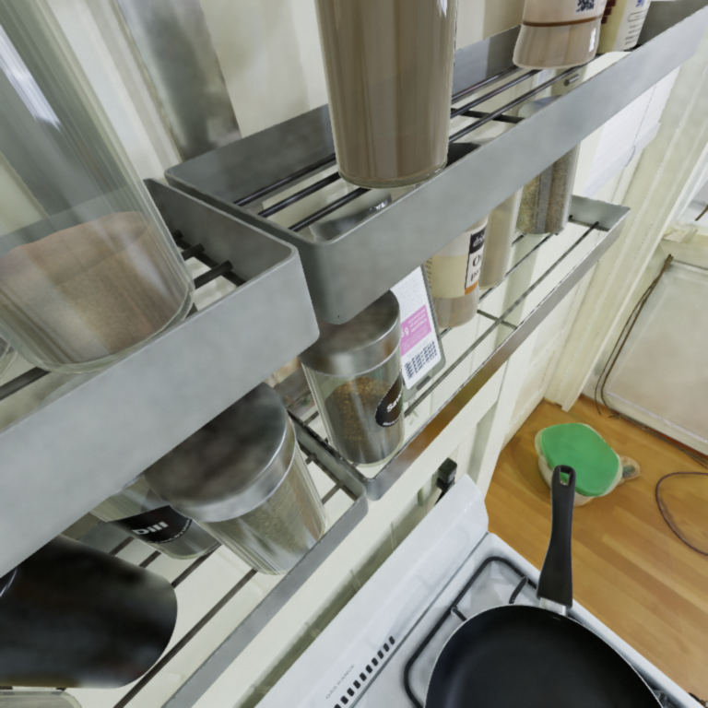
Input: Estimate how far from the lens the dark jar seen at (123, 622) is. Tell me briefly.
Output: The distance between the lens and the dark jar seen at (123, 622) is 130mm.
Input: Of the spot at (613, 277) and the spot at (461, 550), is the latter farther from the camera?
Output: no
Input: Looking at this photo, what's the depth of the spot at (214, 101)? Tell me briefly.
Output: The distance between the lens and the spot at (214, 101) is 131mm.
